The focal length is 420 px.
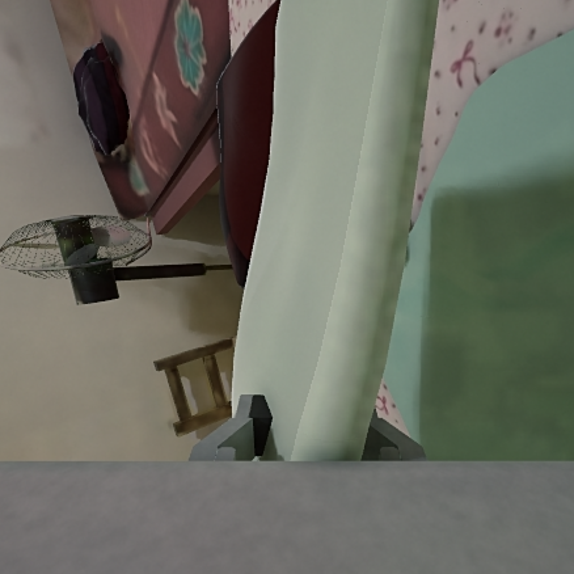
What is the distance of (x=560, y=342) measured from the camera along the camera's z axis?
10.94 inches

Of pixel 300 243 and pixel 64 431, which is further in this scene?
pixel 64 431

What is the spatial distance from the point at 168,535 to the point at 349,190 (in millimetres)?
94

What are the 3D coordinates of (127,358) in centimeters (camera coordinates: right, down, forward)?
(-61.1, 28.4, 161.4)

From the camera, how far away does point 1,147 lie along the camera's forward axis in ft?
4.988

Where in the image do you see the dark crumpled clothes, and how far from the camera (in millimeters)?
[102,85], 1415 millimeters

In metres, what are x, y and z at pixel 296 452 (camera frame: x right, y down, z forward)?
(0.003, 0.050, 0.119)

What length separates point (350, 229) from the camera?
107 mm

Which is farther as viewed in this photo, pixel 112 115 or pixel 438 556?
pixel 112 115

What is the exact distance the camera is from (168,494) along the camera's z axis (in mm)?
100

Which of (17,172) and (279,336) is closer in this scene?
(279,336)

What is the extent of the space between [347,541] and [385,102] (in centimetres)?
9.8

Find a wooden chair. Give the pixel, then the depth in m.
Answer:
(215, 380), 1.671 m

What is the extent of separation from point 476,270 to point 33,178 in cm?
163.8

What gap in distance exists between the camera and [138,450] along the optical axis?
1.588 metres

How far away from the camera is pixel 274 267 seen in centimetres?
18.1

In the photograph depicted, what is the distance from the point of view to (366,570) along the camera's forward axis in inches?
3.16

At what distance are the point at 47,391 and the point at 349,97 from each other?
5.487ft

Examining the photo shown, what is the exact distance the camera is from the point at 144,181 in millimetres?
1536
